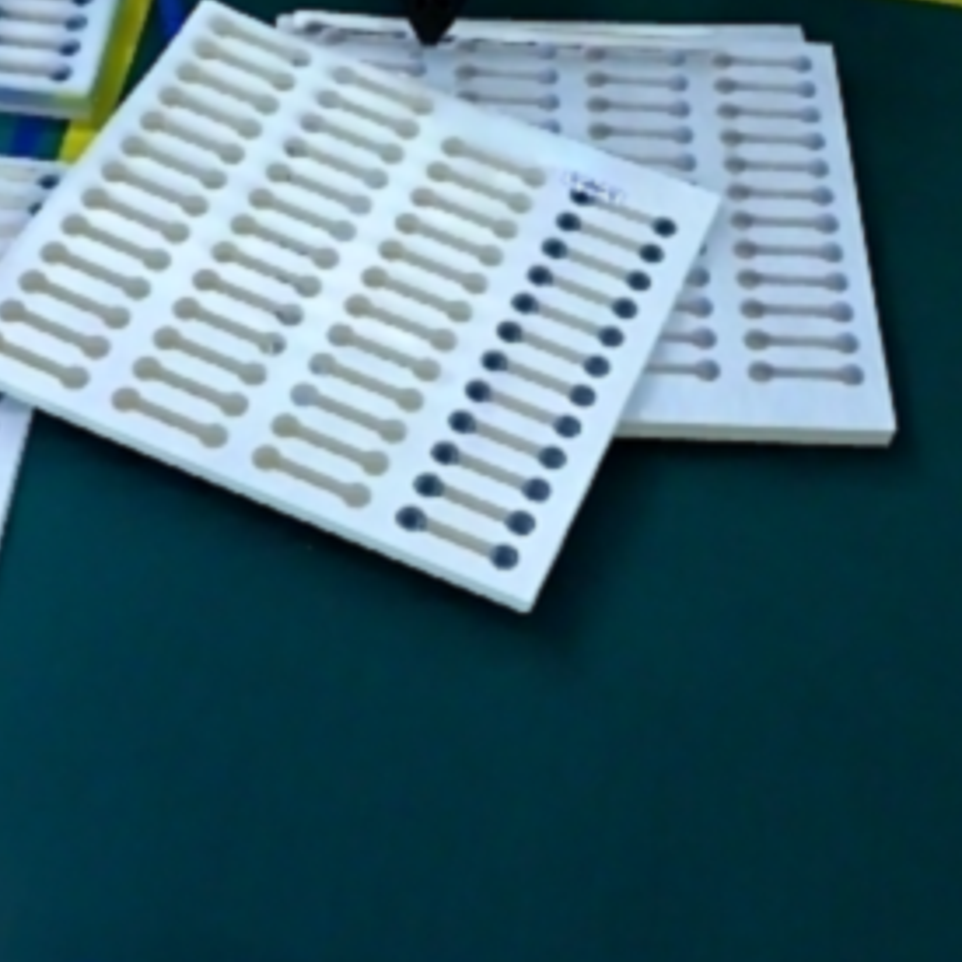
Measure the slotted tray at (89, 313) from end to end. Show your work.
Actual size ~ 24.2 cm
Edges: (70, 171), (625, 406)
Size in the image = sqrt((625 - 70)**2 + (406 - 171)**2) = 603 px
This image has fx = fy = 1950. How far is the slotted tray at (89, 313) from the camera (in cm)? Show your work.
Depth = focal length * actual size / size in the image = 1950 * 24.2 / 603 = 78.3 cm
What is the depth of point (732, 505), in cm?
75.4
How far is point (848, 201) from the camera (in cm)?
83.1
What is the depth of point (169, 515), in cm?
72.5
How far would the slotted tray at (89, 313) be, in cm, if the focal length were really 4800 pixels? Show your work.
Depth = focal length * actual size / size in the image = 4800 * 24.2 / 603 = 192.6 cm
